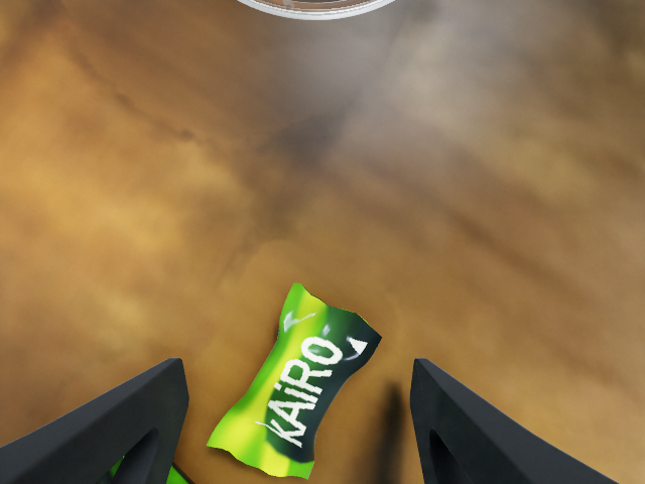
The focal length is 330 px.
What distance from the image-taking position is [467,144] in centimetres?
9.6

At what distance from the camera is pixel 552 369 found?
0.298ft

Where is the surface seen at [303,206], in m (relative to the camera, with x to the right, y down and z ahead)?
(-0.005, -0.010, 0.095)

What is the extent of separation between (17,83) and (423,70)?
119 millimetres

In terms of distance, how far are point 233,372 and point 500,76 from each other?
0.114 m

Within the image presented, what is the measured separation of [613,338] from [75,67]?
171 millimetres

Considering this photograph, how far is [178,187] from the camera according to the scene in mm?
95

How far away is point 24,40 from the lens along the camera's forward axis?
0.099 m

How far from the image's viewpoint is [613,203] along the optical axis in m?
0.095

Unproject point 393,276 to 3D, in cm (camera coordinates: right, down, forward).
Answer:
(2.0, 1.0, 9.3)

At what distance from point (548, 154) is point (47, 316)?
14.7 centimetres

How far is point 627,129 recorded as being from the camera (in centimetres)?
9.7

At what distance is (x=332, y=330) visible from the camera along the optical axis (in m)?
0.085

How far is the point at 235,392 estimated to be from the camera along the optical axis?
90 mm
